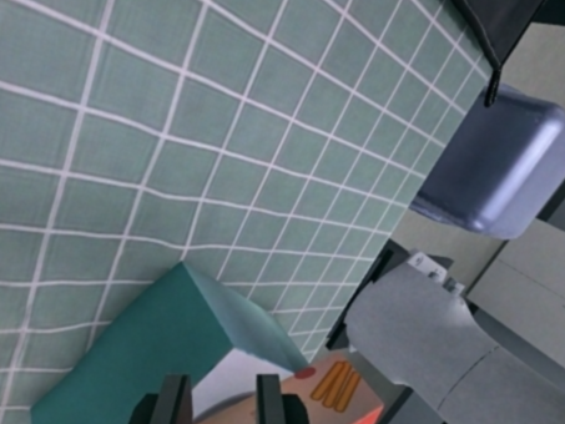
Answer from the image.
what is distance of the point at (524, 223) to the camera
I need it in millimeters.
Answer:
It's 646 mm away.
Camera distance of the point at (498, 79) (millimeters)?
Answer:
It's about 401 mm away.
How far into the scene is the point at (503, 35), counting from the camera (millimeters)?
Answer:
About 364 mm.
Could you estimate how far the point at (526, 407) is from the camera (millimeters)?
Answer:
It's about 373 mm away.
